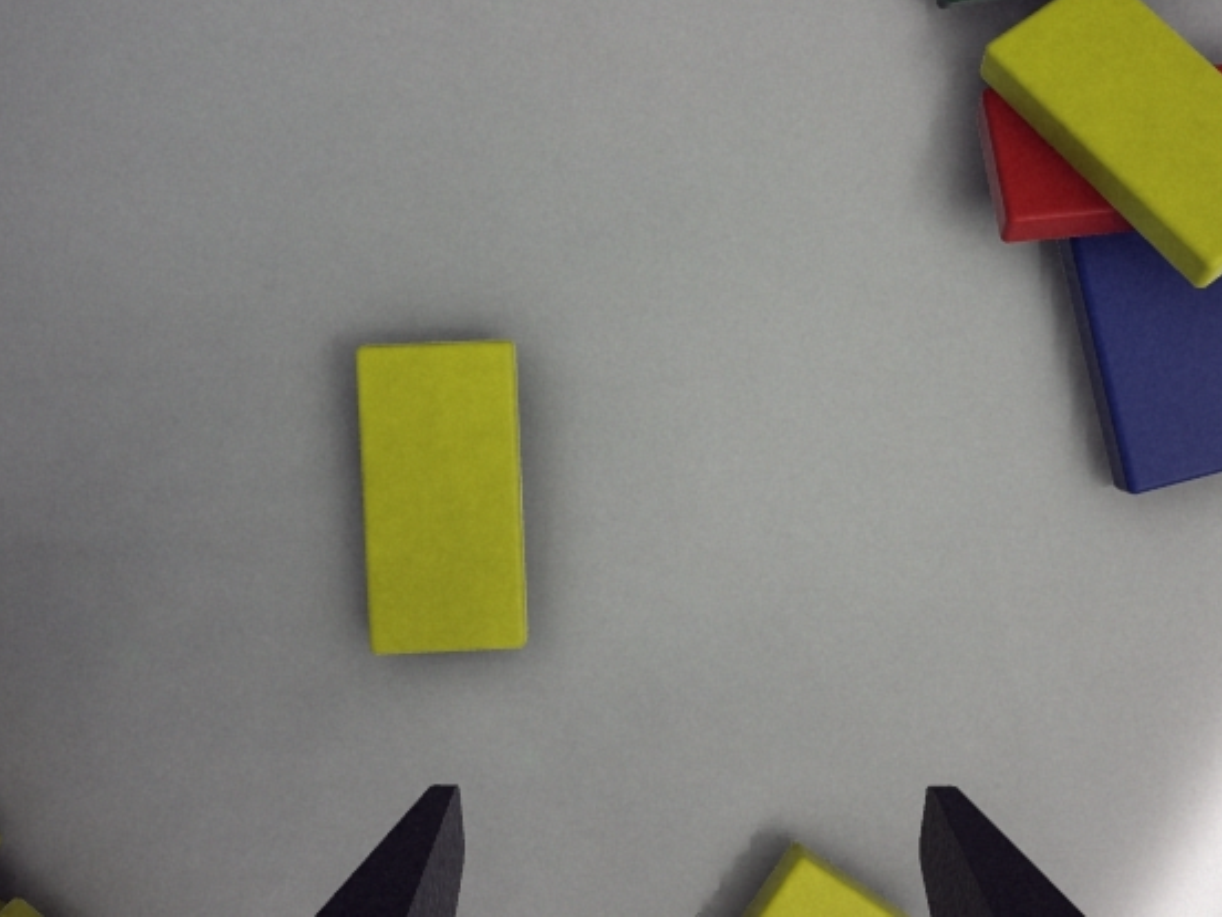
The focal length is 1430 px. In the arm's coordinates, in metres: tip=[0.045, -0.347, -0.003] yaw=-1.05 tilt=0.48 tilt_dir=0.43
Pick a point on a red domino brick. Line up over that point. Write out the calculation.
Red domino brick: at (1050, 189)
Where the gripper would land: (656, 644)
Error right in the image ~ 0.050 m
Error up in the image ~ 0.063 m
Image right, in the arm's axes = (cos(yaw), sin(yaw)) = (cos(-1.05), sin(-1.05)) = (0.498, -0.867)
Image up, in the arm's axes = (-sin(yaw), cos(yaw)) = (0.867, 0.498)
Move = error right * image right + error up * image up = 0.050 * (0.498, -0.867) + 0.063 * (0.867, 0.498) = (0.080, -0.012) m
Target = tip + move = (0.045, -0.347) + (0.080, -0.012) = (0.125, -0.359) m
Distance to move = sqrt(0.080**2 + (-0.012)**2) = 0.081 m
Lined up before the move (within 0.02 m)? 0.081 >= 0.02, so no
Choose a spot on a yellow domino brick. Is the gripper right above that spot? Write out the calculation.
Yellow domino brick: at (432, 601)
Where the gripper would land: (656, 644)
Error right in the image ~ -0.031 m
Error up in the image ~ 0.008 m
Image right, in the arm's axes = (cos(yaw), sin(yaw)) = (cos(-1.05), sin(-1.05)) = (0.498, -0.867)
Image up, in the arm's axes = (-sin(yaw), cos(yaw)) = (0.867, 0.498)
Move = error right * image right + error up * image up = -0.031 * (0.498, -0.867) + 0.008 * (0.867, 0.498) = (-0.009, 0.031) m
Target = tip + move = (0.045, -0.347) + (-0.009, 0.031) = (0.036, -0.316) m
Distance to move = sqrt((-0.009)**2 + 0.031**2) = 0.032 m
Lined up (within 0.02 m)? 0.032 >= 0.02, so no
